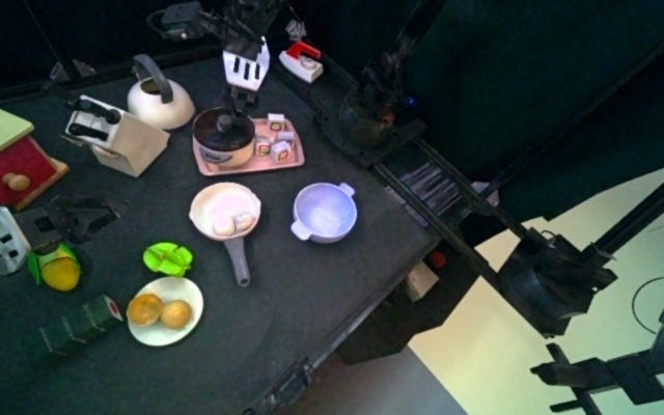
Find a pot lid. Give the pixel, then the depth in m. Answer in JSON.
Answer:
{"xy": [222, 135], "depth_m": 0.548}

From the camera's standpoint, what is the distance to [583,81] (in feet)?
1.631

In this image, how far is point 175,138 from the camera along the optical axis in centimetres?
61.0

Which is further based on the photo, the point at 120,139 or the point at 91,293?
the point at 120,139

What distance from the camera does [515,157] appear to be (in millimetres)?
654

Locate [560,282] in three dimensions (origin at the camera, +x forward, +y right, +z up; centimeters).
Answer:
(53.1, 42.2, -13.9)

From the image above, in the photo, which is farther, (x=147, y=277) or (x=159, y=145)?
(x=159, y=145)

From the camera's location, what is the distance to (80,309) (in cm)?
38.2

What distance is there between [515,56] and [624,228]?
0.355 meters

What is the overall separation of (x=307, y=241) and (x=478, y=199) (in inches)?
17.89

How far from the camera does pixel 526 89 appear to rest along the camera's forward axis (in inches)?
21.96

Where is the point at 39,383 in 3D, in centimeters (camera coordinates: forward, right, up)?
(36.4, -36.9, -22.2)

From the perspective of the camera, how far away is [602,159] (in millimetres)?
572

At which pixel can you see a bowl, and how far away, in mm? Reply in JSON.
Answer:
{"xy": [336, 209], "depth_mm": 601}

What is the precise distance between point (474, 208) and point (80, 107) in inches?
30.61

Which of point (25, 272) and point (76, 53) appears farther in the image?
point (76, 53)

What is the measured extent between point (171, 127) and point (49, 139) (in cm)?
20.9

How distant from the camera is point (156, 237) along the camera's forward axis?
0.493m

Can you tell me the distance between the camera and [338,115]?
28.25 inches

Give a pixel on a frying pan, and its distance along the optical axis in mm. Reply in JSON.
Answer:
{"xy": [205, 212], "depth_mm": 535}

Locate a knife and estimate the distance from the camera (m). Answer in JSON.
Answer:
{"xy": [72, 128], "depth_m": 0.387}
